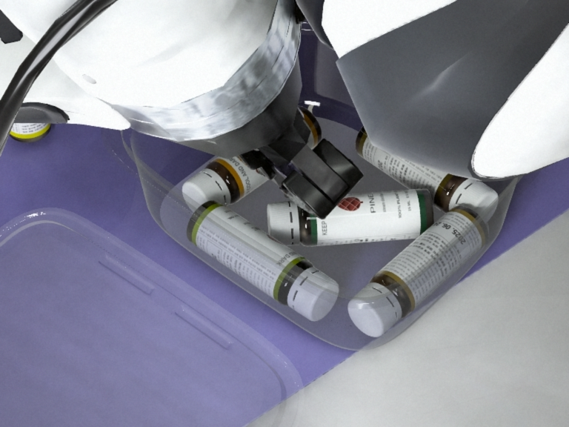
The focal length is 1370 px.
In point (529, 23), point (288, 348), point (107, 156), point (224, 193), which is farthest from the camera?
point (107, 156)

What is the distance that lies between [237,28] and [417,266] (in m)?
0.211

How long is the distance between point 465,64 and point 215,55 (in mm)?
120

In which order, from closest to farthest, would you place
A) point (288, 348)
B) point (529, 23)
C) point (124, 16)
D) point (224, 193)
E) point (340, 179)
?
point (529, 23), point (124, 16), point (340, 179), point (288, 348), point (224, 193)

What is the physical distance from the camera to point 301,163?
1.901ft

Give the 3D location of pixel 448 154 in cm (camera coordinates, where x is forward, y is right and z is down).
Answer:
(37.7, 4.5, -1.6)

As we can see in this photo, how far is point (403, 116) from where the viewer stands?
367 millimetres

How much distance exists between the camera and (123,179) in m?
0.703

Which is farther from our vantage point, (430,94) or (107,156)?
(107,156)

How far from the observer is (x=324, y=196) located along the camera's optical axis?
22.90 inches

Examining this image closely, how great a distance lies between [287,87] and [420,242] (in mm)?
130

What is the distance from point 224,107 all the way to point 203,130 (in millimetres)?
20

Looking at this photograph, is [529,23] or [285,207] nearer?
[529,23]

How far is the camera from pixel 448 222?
64.1cm

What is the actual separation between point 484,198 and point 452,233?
0.094 ft

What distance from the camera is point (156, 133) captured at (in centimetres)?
50.3

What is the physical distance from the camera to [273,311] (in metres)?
0.641

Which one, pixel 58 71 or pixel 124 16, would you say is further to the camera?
pixel 58 71

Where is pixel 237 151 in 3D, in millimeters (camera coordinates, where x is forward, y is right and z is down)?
(556, -19, -25)

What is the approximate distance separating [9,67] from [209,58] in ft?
0.290

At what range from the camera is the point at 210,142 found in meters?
0.537

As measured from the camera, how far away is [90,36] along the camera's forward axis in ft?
1.295

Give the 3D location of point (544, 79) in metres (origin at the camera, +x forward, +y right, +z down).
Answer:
(0.352, 0.067, -0.034)
